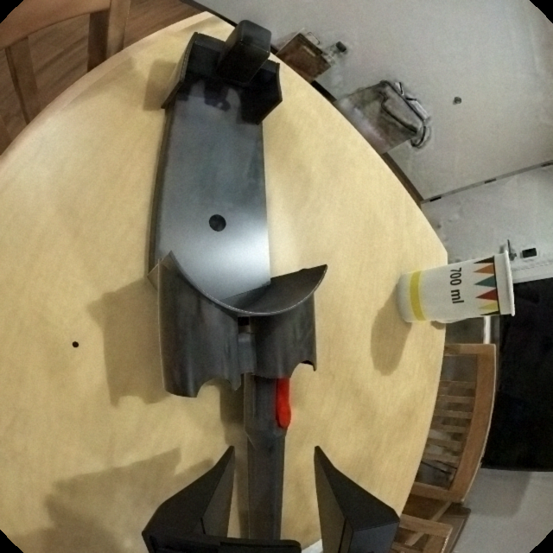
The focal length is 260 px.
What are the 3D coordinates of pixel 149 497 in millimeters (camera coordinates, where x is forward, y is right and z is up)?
(129, -97, -169)

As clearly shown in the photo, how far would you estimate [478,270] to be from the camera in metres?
0.265

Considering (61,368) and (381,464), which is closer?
(61,368)

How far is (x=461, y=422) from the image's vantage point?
1192mm

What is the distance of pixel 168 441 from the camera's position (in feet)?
0.495

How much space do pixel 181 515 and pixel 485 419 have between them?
31.80 inches

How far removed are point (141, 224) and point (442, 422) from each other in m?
1.956

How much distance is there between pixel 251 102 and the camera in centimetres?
23.6

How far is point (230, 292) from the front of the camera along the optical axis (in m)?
0.193

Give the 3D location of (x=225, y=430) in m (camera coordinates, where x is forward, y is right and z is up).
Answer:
(0.179, -0.041, -0.124)

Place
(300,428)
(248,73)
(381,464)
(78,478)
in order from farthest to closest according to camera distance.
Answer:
1. (381,464)
2. (300,428)
3. (248,73)
4. (78,478)

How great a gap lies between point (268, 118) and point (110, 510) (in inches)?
15.95

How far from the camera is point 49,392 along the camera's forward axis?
10.9 centimetres

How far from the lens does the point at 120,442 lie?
130mm

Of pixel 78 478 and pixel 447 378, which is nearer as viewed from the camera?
pixel 78 478

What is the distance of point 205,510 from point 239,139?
0.271m

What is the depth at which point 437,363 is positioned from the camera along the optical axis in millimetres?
451
